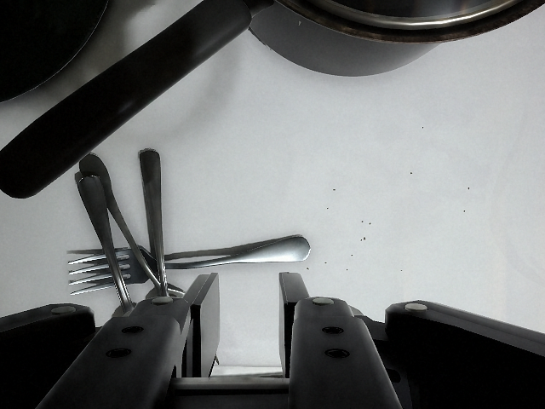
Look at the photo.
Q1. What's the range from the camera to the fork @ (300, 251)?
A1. Approx. 33.7 cm.

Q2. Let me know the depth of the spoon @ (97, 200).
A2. Approx. 32.3 cm.

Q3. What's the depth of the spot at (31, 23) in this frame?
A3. Approx. 31.2 cm.

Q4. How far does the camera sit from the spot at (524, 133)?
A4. Approx. 34.6 cm.

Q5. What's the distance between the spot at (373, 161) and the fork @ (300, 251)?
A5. Approx. 8.6 cm.

